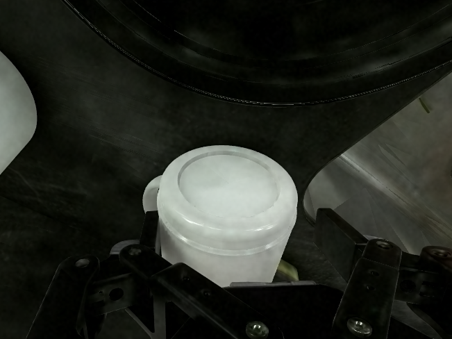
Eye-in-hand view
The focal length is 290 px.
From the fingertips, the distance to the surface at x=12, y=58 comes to 144 mm.
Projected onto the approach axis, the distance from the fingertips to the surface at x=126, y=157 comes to 26 mm.
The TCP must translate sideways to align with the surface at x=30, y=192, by 142 mm left.
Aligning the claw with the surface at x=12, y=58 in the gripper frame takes 115 mm left and 85 mm up.
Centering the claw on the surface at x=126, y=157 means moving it 64 mm left and 29 mm up.
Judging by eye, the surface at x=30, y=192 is 214 mm from the camera.
